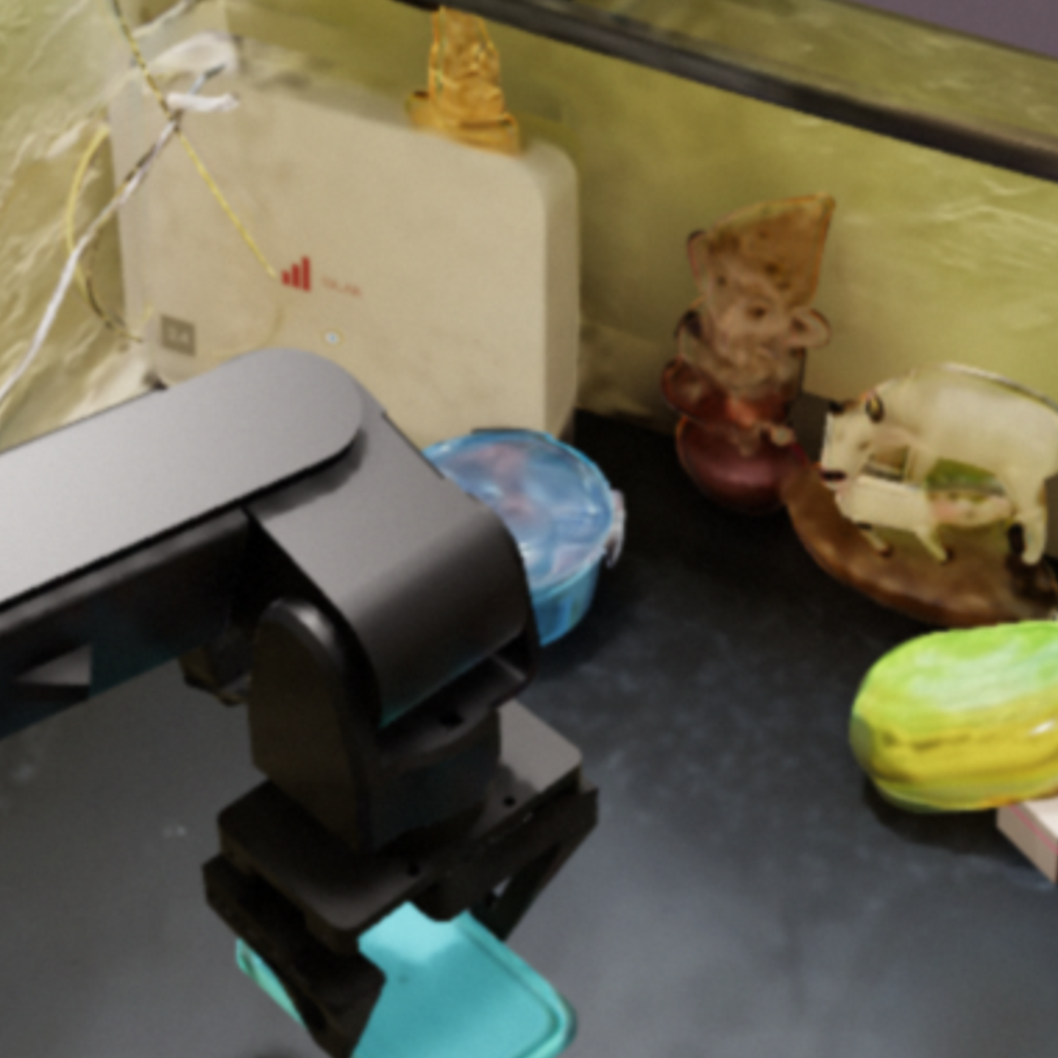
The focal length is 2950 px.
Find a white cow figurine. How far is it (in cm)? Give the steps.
Location: (909, 508)
Endpoints: (903, 612), (975, 367)
Apparent size = sqrt((975 - 903)^2 + (612 - 367)^2) = 255 px
Actual size: about 10.9 cm
Distance from the camera = focal length * actual size / apparent size = 2950 * 10.9 / 255 = 126.1 cm
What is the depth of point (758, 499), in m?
1.29
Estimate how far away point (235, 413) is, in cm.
87.4
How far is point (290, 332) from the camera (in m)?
1.30
